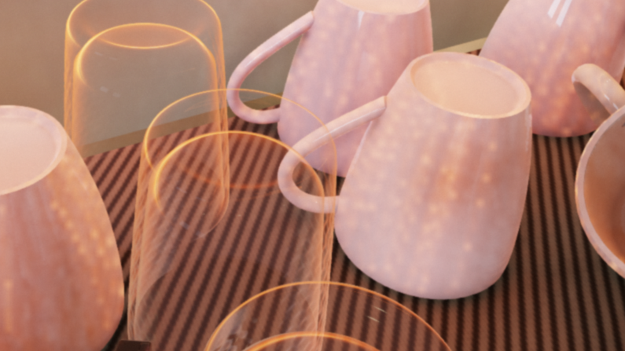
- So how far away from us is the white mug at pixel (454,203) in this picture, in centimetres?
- about 26.9 cm
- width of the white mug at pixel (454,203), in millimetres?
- about 72 mm
